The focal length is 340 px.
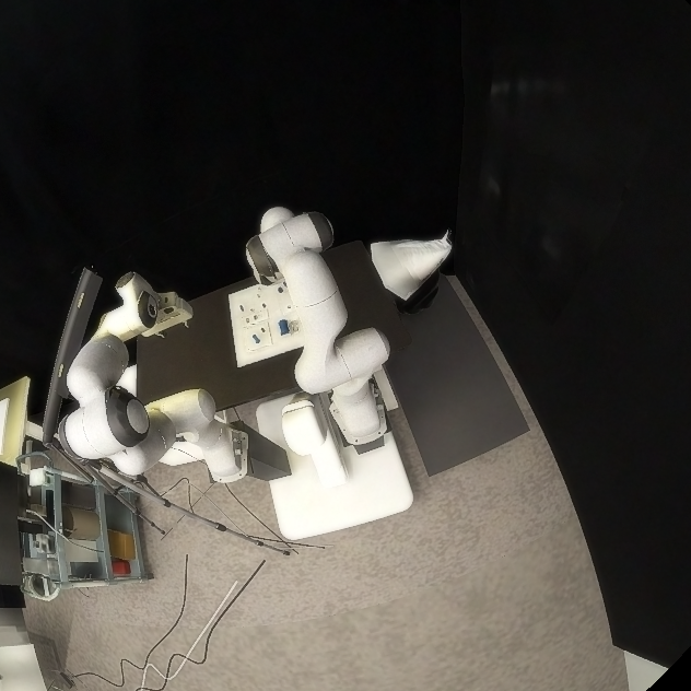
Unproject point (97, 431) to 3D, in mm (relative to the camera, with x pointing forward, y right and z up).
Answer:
(481, -442, -164)

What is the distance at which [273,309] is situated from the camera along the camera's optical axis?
54.98 inches

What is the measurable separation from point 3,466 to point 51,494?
291mm

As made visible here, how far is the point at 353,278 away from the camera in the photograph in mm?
1426

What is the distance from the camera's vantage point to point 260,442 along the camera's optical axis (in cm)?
134.9

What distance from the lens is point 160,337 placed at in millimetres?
1426

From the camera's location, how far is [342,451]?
5.540ft

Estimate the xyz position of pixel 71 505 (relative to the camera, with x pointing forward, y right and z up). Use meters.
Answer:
(1.266, -1.468, -0.916)

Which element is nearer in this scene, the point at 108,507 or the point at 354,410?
the point at 354,410

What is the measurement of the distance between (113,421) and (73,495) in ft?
4.894

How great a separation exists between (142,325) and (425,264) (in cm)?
135.0

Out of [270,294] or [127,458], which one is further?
[270,294]

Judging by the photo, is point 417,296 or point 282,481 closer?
point 282,481

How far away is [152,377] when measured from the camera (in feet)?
4.350

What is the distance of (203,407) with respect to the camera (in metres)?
0.823

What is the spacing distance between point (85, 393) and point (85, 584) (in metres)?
1.433

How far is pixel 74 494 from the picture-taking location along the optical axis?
1.293 metres
